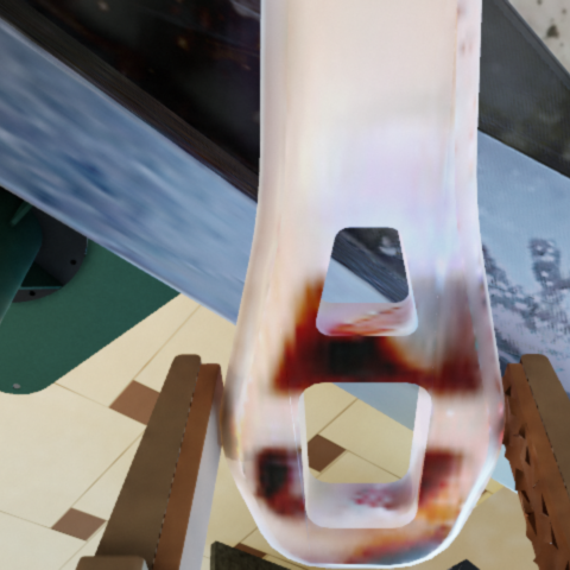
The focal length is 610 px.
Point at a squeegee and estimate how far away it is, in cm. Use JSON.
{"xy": [363, 75], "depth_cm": 6.9}
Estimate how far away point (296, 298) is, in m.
0.081
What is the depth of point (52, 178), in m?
0.156
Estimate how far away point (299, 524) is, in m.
0.101
